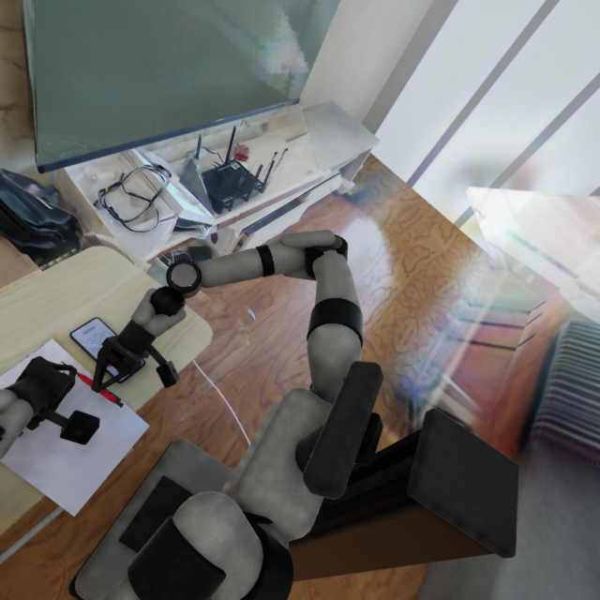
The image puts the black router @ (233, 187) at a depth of 169 cm.
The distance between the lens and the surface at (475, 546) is 45 cm.
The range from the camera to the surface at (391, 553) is 55 cm.
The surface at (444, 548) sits 48 cm from the camera.
